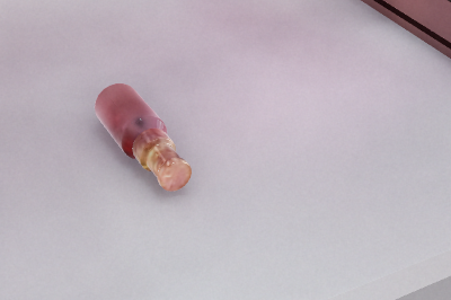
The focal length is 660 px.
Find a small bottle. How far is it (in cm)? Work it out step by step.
Location: (122, 105)
Edges: (125, 154), (162, 120)
Size in the image = √((162 - 125)² + (154 - 120)²) = 50 px
Real size ≈ 1.9 cm
Depth = focal length · real size / size in the image = 660 · 1.9 / 50 = 25.1 cm
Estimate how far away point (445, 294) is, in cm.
29.5
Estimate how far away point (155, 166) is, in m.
0.238
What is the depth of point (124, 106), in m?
0.257
